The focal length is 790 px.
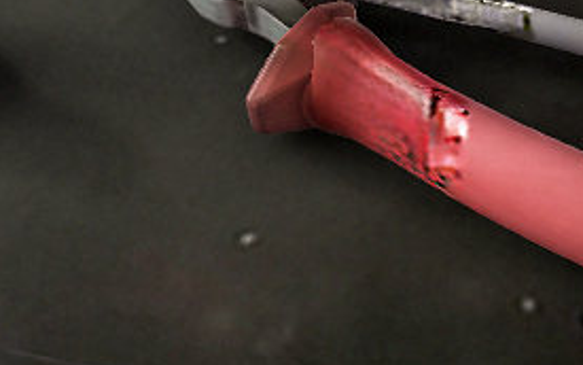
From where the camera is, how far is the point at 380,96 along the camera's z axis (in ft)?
0.464

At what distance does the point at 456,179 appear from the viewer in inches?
5.43

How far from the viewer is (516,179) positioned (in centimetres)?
13.1

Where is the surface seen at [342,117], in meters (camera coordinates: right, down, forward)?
(0.010, -0.012, 0.148)

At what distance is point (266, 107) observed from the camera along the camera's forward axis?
0.488 feet

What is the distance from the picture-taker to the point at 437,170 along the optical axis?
0.140 m

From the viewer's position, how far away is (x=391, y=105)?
0.141m

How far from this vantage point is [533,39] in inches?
6.19

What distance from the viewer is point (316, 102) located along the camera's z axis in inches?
5.84

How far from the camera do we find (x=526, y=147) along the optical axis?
0.132 m

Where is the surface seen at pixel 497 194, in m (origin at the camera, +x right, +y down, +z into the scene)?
(0.035, 0.002, 0.134)

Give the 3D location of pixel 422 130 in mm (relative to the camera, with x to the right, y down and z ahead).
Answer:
(23, -9, 138)
